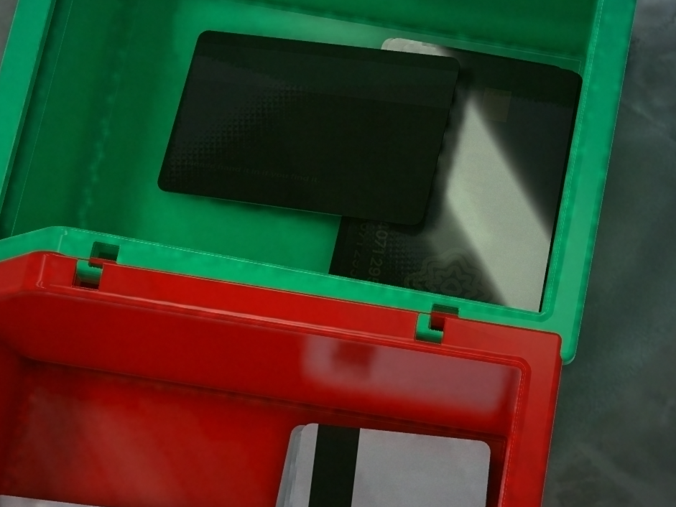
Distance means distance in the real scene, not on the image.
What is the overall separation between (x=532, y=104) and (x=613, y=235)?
0.047 meters

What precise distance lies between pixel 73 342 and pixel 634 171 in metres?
0.179

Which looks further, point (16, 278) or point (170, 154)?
point (170, 154)

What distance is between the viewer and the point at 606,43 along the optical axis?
57.1 centimetres

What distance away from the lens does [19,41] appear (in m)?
0.623

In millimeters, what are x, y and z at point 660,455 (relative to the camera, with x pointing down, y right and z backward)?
(59, 94, -620)

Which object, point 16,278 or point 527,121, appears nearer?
point 16,278

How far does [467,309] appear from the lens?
0.550 meters

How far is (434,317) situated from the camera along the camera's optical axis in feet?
1.805

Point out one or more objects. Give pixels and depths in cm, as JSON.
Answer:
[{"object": "black card", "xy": [353, 155], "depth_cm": 63.0}]

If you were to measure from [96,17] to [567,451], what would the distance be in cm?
19.3

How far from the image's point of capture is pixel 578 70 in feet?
2.142

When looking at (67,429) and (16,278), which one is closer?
(16,278)

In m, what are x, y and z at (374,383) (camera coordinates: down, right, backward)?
(0.036, 0.010, -0.587)

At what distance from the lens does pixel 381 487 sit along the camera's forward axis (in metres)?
0.599

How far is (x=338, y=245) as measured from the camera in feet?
2.053

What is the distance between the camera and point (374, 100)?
24.98 inches

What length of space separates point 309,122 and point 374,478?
11.2 centimetres
